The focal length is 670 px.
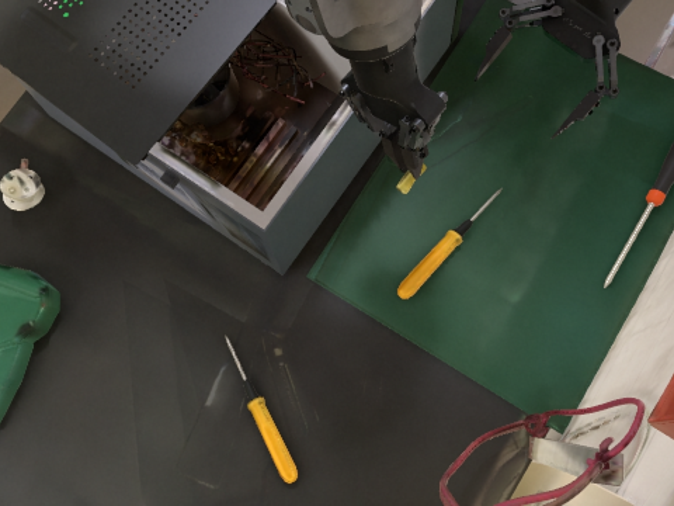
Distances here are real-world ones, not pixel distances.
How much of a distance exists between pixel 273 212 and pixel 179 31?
221mm

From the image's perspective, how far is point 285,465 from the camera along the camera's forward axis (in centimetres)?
70.2

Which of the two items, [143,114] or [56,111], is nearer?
[143,114]

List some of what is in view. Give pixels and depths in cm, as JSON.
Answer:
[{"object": "yellow screwdriver", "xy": [253, 404], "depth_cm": 72.0}, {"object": "dark grey panel", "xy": [106, 106], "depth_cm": 66.3}]

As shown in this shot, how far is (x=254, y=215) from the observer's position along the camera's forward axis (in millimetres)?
625

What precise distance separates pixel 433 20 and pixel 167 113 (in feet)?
0.953

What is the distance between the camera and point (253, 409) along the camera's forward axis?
0.721m

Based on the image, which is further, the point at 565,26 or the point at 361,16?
the point at 565,26

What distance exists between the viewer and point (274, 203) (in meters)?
0.626

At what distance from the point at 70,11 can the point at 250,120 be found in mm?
225

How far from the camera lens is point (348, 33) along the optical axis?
0.444 m

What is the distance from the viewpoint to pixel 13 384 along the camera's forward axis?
0.743 meters

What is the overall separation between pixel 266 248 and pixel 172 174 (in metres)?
0.119

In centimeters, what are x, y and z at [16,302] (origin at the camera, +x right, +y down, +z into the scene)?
(-36.6, 5.7, 75.2)

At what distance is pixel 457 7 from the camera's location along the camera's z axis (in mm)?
745

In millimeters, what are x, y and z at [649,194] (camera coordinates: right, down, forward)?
(347, -65, 747)

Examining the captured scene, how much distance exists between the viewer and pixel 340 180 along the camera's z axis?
74.1cm

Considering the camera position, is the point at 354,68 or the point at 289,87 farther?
the point at 289,87
